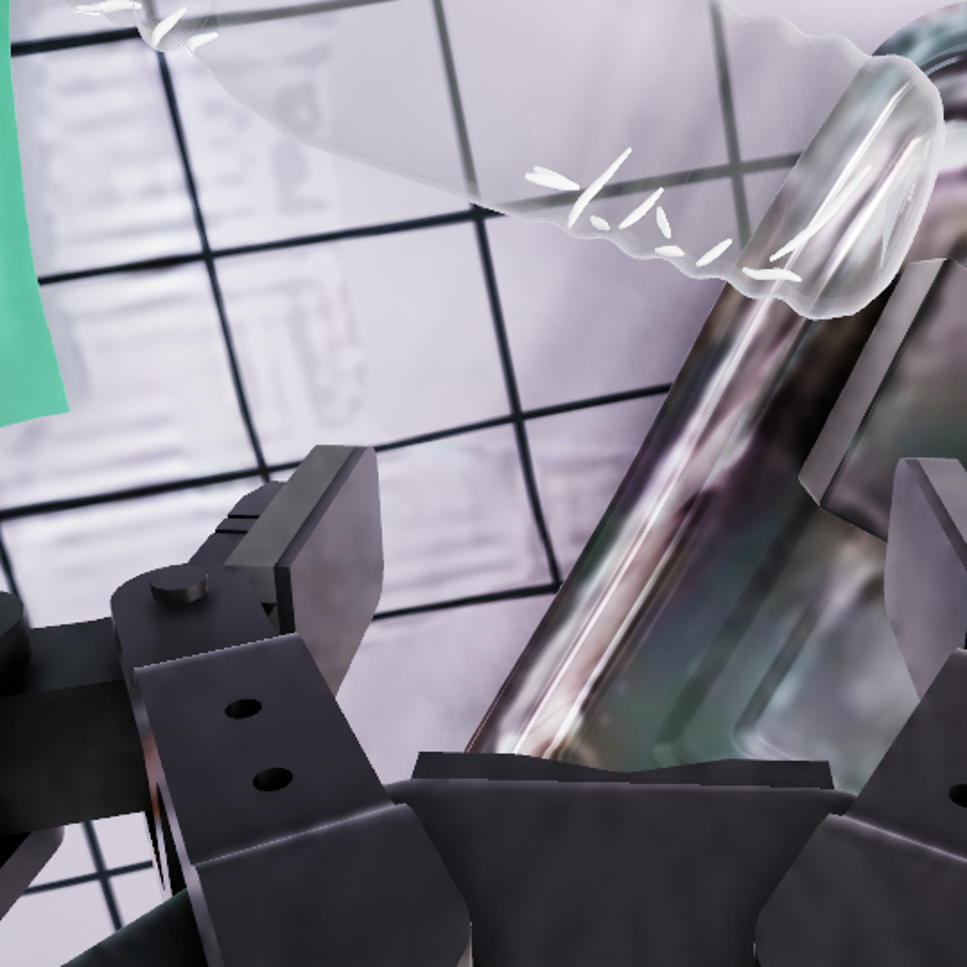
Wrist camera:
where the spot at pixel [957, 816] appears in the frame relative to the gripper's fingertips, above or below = Below.
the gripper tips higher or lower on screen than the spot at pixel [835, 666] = Higher.
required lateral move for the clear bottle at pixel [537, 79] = Left.
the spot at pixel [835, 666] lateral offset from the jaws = Right: 3.8 cm.
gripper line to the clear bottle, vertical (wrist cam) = Up: 5.3 cm.
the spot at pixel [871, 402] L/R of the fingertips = Right.
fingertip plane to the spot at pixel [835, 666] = 6.5 cm.
